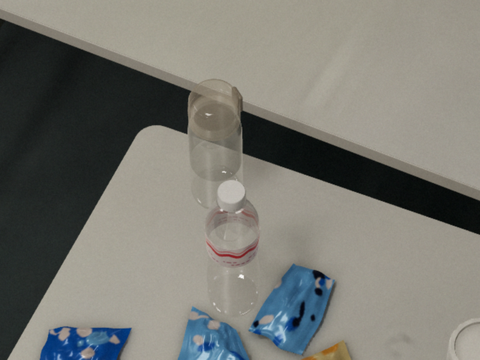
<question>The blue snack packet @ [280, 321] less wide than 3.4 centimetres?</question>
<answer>nope</answer>
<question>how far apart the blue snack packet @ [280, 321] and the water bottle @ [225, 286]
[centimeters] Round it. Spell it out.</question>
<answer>nine centimetres</answer>
